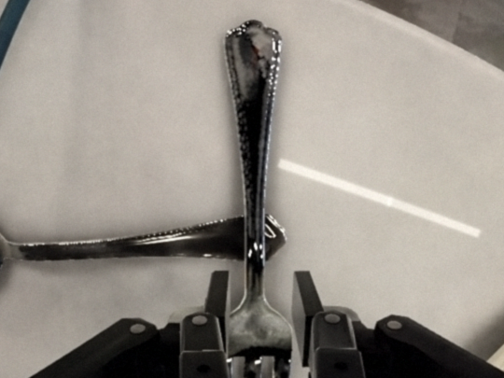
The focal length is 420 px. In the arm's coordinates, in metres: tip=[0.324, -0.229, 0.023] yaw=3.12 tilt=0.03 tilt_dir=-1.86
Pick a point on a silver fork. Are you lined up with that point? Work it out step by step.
Silver fork: pixel (256, 70)
Going straight down, the gripper lands at: (257, 272)
Error right in the image ≈ 0.000 m
Error up in the image ≈ 0.090 m
Image right, in the arm's axes = (cos(yaw), sin(yaw)) = (cos(3.12), sin(3.12)) = (-1.000, 0.022)
Image up, in the arm's axes = (-sin(yaw), cos(yaw)) = (-0.022, -1.000)
Move = error right · image right + error up · image up = 0.000 · (-1.000, 0.022) + 0.090 · (-0.022, -1.000) = (-0.002, -0.090) m
Goal = tip + move = (0.324, -0.229) + (-0.002, -0.090) = (0.322, -0.319) m
Length of the move = √((-0.002)² + (-0.090)²) = 0.090 m
Lined up (within 0.02 m)? 0.090 ≥ 0.02, so no
